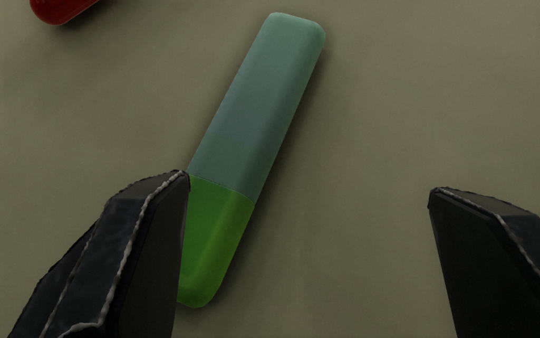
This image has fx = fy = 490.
Horizontally, pixel (500, 182) is offset from the gripper to the right.
In the gripper frame, the vertical correction needed to align with the green highlighter seen at (286, 49) is 6mm up.
To point straight at pixel (88, 202), the robot's hand shifts in its camera picture down.
In this image, pixel (334, 318) sits on the gripper's right.
Only counting the approach direction, the green highlighter seen at (286, 49) is forward of the fingertip plane by 86mm.
